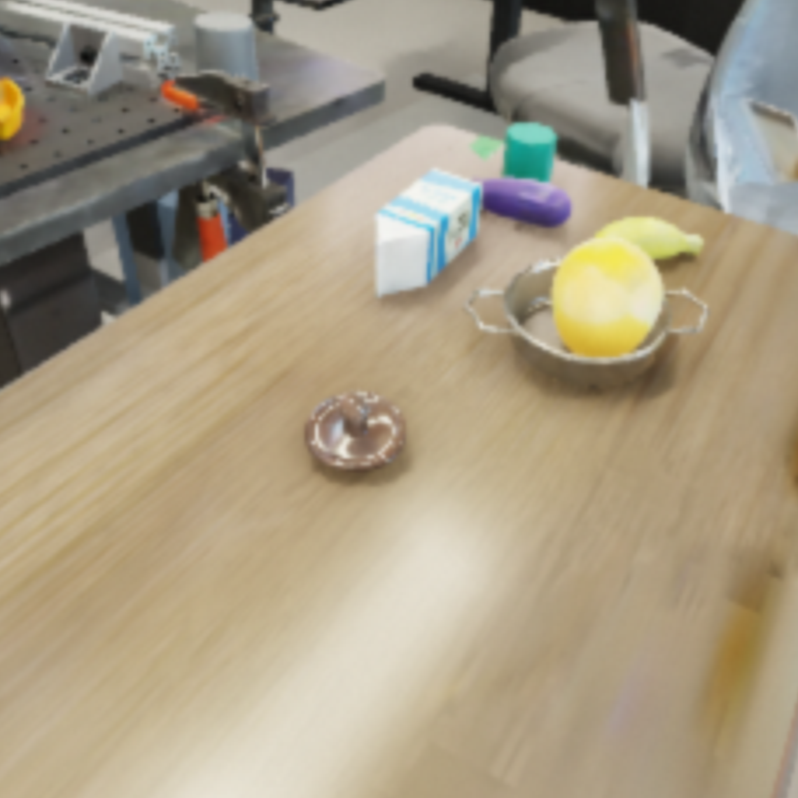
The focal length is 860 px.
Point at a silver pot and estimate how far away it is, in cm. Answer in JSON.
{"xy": [533, 299], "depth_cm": 54.1}
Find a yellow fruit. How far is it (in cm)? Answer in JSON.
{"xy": [600, 295], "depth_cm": 47.1}
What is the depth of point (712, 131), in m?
1.093
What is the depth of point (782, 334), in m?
0.551
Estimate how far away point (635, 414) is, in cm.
47.5
